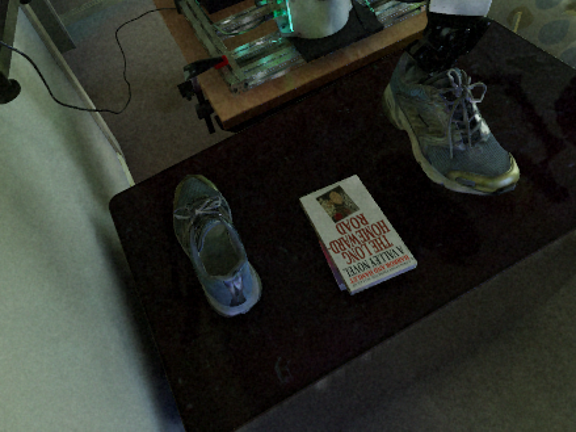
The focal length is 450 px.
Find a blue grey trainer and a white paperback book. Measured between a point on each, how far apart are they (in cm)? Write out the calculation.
Blue grey trainer: pixel (197, 218), depth ≈ 71.1 cm
White paperback book: pixel (364, 265), depth ≈ 65.8 cm
Difference across the image ≈ 25.9 cm
Depth difference = 71.1 − 65.8 = 5.3 cm
Straight-line distance = √(difference across the image² + depth difference²) = √(25.9² + 5.3²) = 26.4 cm
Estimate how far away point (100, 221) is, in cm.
95.3
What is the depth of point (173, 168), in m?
0.90
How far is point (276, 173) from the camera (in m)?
0.84
